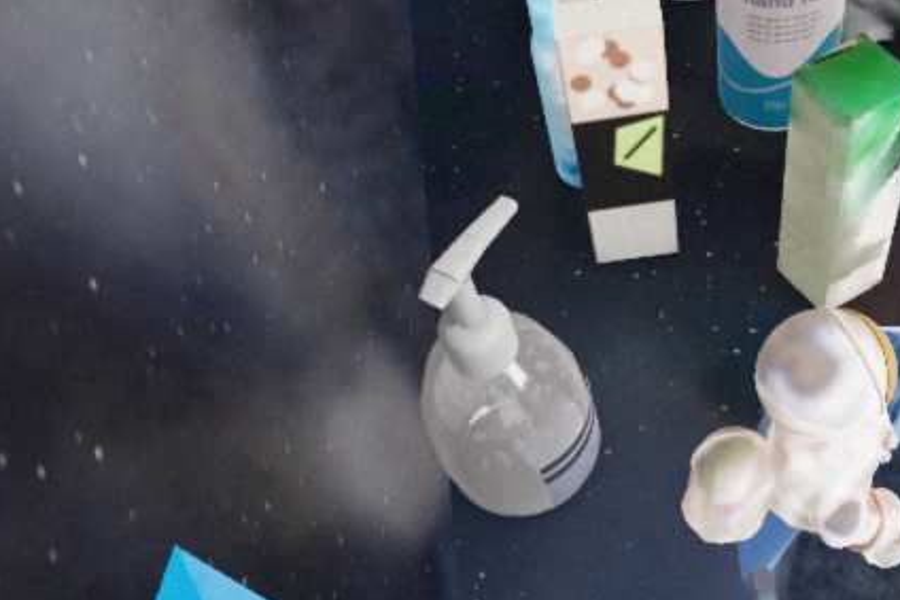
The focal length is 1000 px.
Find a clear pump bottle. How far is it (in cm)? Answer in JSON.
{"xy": [518, 444], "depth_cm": 43.9}
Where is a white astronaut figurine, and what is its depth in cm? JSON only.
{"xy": [828, 473], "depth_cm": 27.2}
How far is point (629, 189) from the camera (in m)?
0.52
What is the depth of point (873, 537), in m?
0.29
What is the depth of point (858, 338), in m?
0.24
